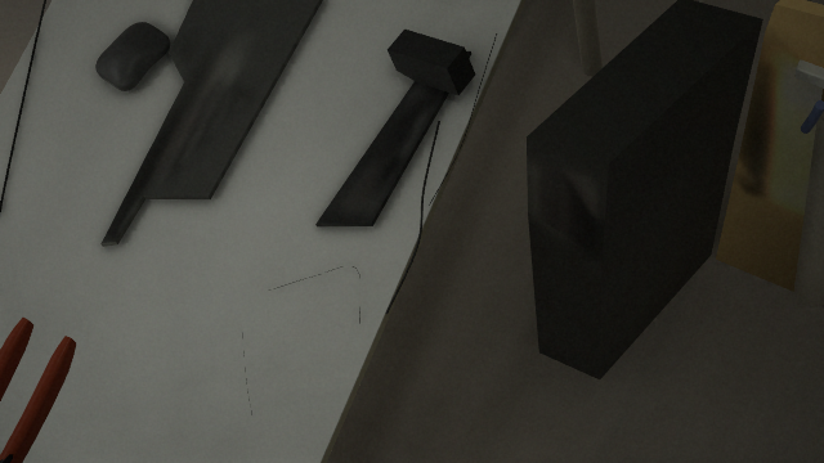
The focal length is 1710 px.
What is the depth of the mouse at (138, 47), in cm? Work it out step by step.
True size ≈ 10.5 cm
Opposite edges: (107, 82), (156, 28)
Apparent size = √((156 − 107)² + (82 − 28)²) = 73 px
Depth = focal length × true size / apparent size = 1710 × 10.5 / 73 = 246.0 cm
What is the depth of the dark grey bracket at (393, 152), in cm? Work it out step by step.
True size ≈ 26.5 cm
Opposite edges: (363, 226), (440, 39)
Apparent size = √((440 − 363)² + (226 − 39)²) = 202 px
Depth = focal length × true size / apparent size = 1710 × 26.5 / 202 = 224.3 cm
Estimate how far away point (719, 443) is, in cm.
280.5
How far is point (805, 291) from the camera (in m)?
2.824
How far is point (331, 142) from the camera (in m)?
2.319
